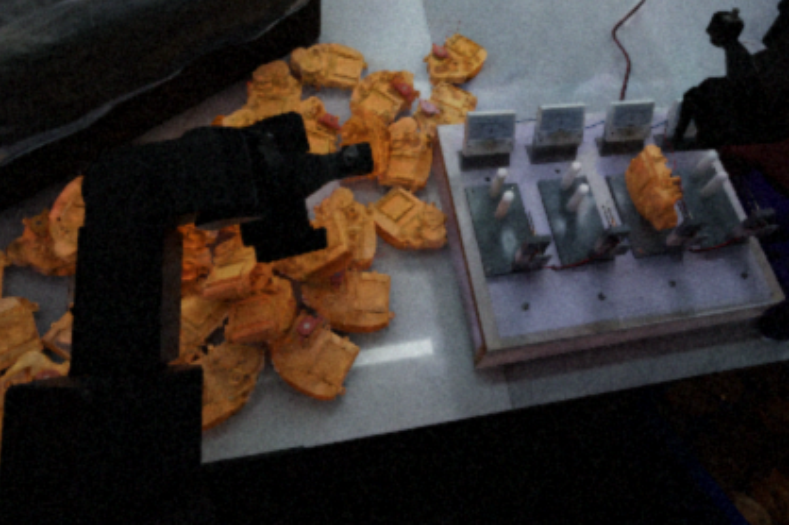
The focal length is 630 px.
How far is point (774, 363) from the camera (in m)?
0.838
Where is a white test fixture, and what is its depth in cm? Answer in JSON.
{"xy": [491, 218], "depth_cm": 77.8}
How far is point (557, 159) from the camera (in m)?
0.849
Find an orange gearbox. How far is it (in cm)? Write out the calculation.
Location: (410, 229)
Opposite edges: (373, 218), (447, 218)
Size in pixels = 447 - 373 = 74 px
True size: about 9.4 cm
Distance = focal length * true size / size in pixels = 630 * 9.4 / 74 = 80.0 cm
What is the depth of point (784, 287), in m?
0.813
